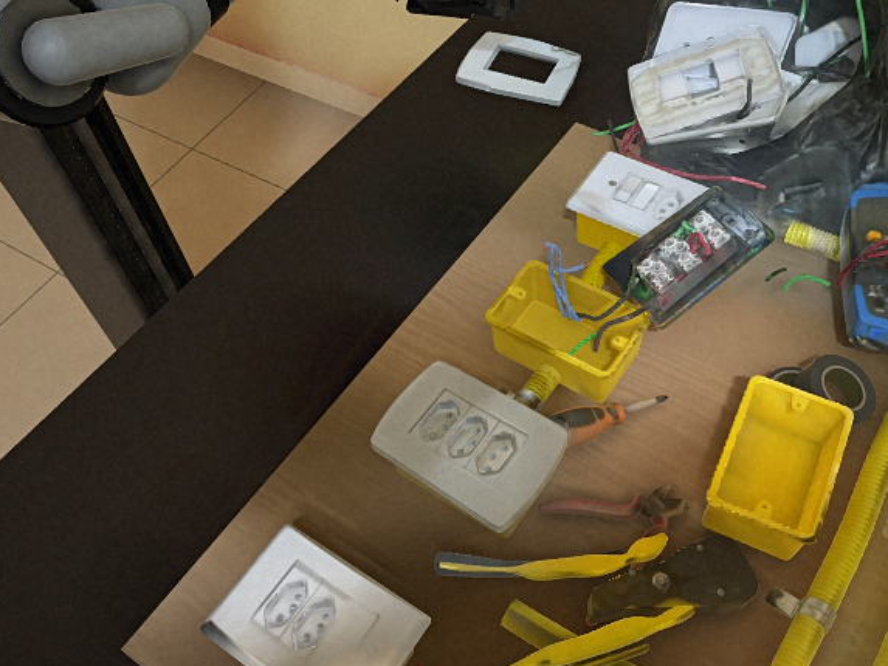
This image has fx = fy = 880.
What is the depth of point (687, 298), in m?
0.640
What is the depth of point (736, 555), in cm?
56.8
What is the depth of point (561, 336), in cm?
69.6
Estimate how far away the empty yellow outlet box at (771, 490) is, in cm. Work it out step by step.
Real size ≈ 11.1 cm
Edge pixels: (751, 546), (807, 392)
Size in the image = √((807 - 751)² + (546 - 392)²) = 164 px
Distance = focal length · real size / size in the image = 880 · 11.1 / 164 = 59.6 cm
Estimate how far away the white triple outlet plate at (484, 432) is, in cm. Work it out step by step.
Real size ≈ 12.2 cm
Edge pixels: (401, 393), (543, 488)
Size in the image = √((543 - 401)² + (488 - 393)²) = 171 px
Distance = focal length · real size / size in the image = 880 · 12.2 / 171 = 62.8 cm
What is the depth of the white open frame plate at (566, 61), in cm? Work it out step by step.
Real size ≈ 11.9 cm
Edge pixels: (465, 56), (574, 78)
Size in the image = √((574 - 465)² + (78 - 56)²) = 111 px
Distance = focal length · real size / size in the image = 880 · 11.9 / 111 = 94.3 cm
